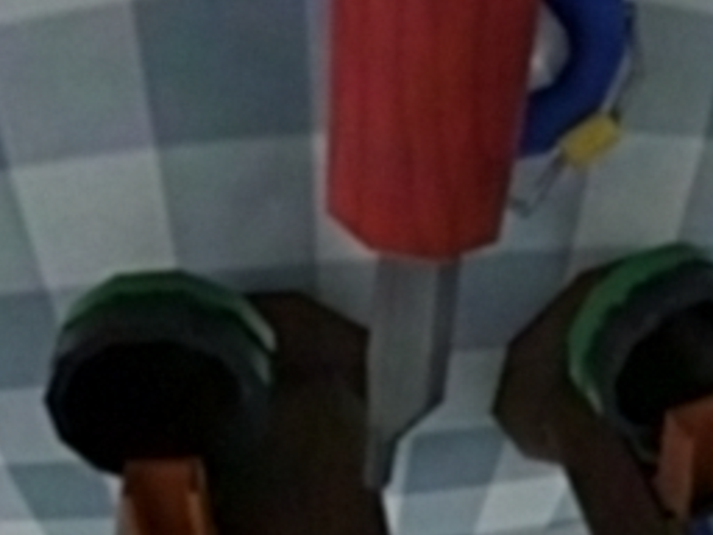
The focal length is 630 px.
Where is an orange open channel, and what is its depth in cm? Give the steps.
Location: (182, 528)
Edges: (125, 522), (208, 505)
Apparent size = sqrt((208 - 125)^2 + (522 - 505)^2) = 85 px
Real size ≈ 2.4 cm
Distance = focal length * real size / apparent size = 630 * 2.4 / 85 = 17.8 cm
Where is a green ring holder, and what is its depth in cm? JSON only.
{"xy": [129, 288], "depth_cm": 16.4}
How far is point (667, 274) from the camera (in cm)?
16.8
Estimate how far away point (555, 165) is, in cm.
17.2
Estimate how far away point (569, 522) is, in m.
0.397
